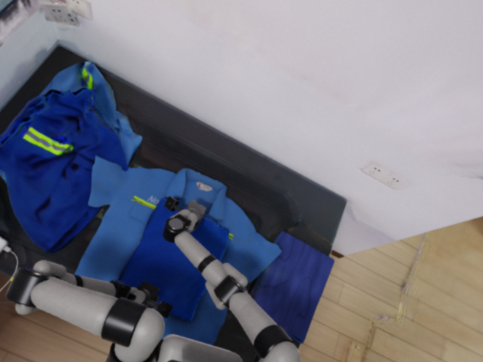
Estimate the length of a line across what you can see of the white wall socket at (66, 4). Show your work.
True size ≈ 16.9 cm
Opposite edges: (41, 0), (90, 8)
Apparent size = √((90 - 41)² + (8 - 0)²) = 50 px
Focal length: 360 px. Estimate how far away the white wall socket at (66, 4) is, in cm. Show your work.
Depth = focal length × true size / apparent size = 360 × 16.9 / 50 = 121.7 cm
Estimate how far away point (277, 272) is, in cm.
148.0
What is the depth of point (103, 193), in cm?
135.2
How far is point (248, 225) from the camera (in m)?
1.50
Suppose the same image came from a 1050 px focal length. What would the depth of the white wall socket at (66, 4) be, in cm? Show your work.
Depth = focal length × true size / apparent size = 1050 × 16.9 / 50 = 354.9 cm
